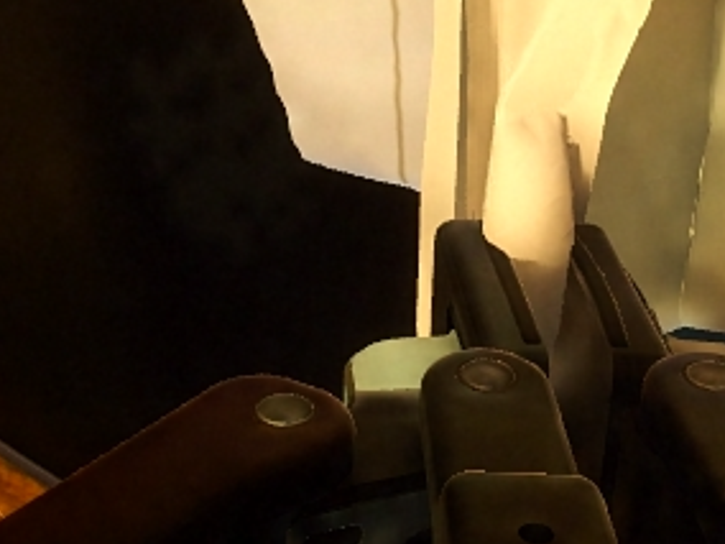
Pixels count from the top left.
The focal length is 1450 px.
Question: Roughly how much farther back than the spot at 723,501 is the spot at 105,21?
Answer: 0.210 metres

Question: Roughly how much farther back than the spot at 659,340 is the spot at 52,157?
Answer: 0.206 metres

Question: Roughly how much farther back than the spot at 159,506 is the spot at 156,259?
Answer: 0.247 metres

